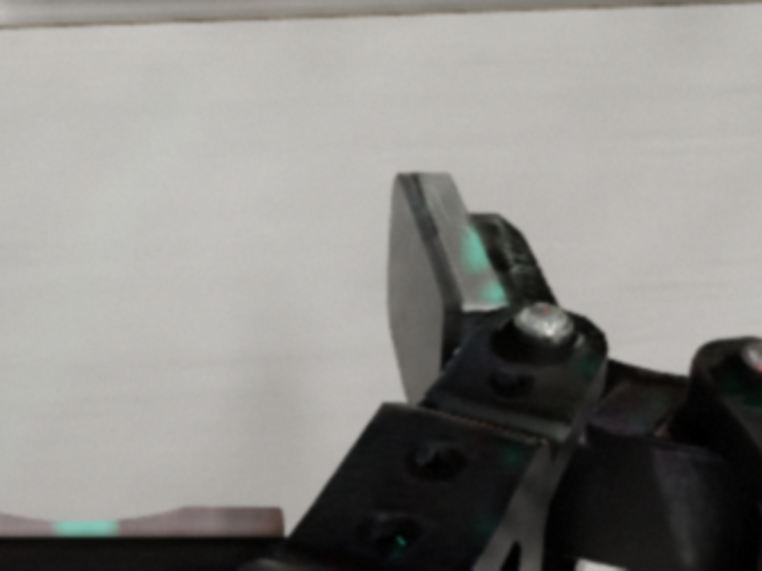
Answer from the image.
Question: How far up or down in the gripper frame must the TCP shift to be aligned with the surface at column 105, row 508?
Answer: The up/down offset of the surface at column 105, row 508 from the tool axis, in the gripper's own frame, is 8.9 cm down.

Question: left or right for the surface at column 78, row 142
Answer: Left, I think.

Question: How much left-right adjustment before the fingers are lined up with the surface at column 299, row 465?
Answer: 2.7 cm right to line up with the surface at column 299, row 465.

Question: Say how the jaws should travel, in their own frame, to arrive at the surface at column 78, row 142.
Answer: In the end effector's own frame, reaching the surface at column 78, row 142 takes a move of 1.4 cm left, 1.5 cm down and 6.7 cm forward.

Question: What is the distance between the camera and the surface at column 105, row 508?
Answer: 26.1 cm, roughly.

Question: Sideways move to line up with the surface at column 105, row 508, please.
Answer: Just about 1.1 cm left.

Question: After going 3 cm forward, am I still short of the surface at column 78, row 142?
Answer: yes

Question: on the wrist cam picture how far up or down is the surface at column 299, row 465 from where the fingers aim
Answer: That's 8.2 cm down, gripper frame.

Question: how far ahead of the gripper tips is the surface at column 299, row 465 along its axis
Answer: 6.3 cm from the fingertips.

